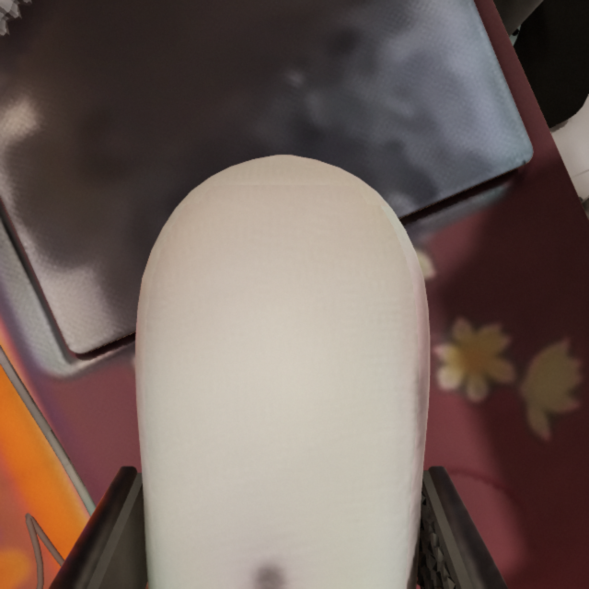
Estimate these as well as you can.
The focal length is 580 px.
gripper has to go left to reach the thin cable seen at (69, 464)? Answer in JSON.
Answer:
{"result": true}
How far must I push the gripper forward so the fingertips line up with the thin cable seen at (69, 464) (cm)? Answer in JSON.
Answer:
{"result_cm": 7.2}
